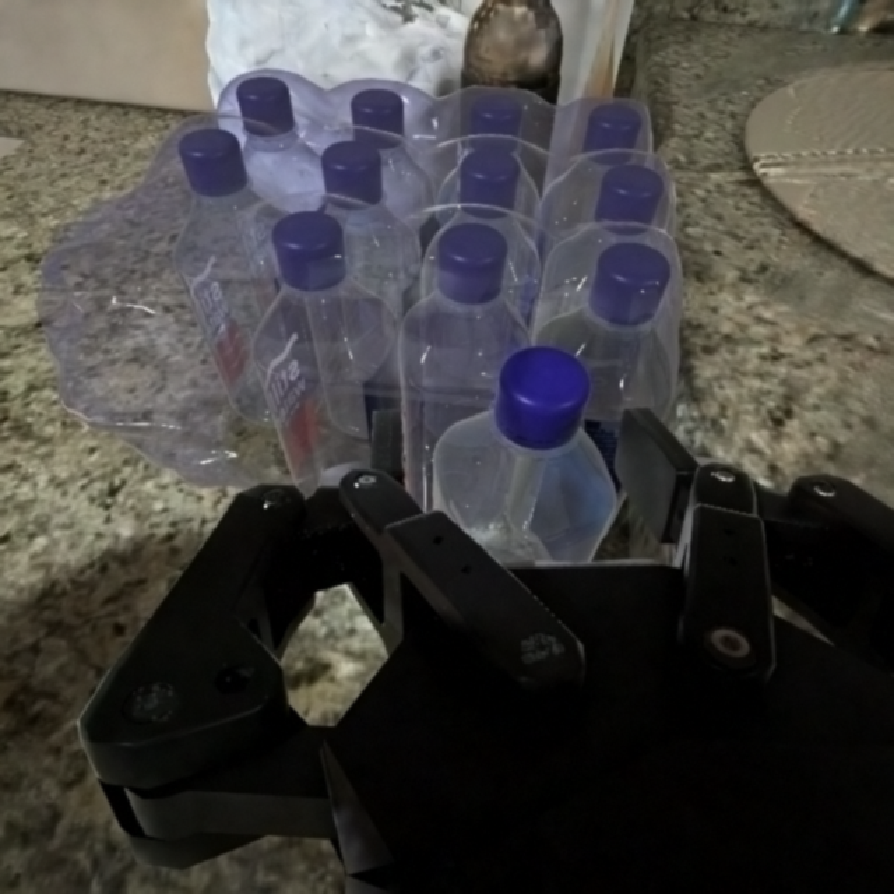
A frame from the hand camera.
1. Estimate the sideways and vertical offset of the spot at pixel (x=563, y=6) from the gripper's line of sight. (Unit: centimeters) Number only. Count right and up as positive.
(+10.1, +17.3)
2. For the gripper to line up with the spot at pixel (x=710, y=123), what vertical move in the gripper frame is needed (centimeters)? Number only. Positive means up.
+9.3
3. By how much, and which way, is the spot at pixel (x=70, y=780) off to the side of the gripper (centimeters)? Number only. Count right as positive.
-19.0
4. How far to the left or right of where the gripper is pointing is the spot at pixel (x=710, y=123) (centimeters)? Number only. Positive means right.
+21.0
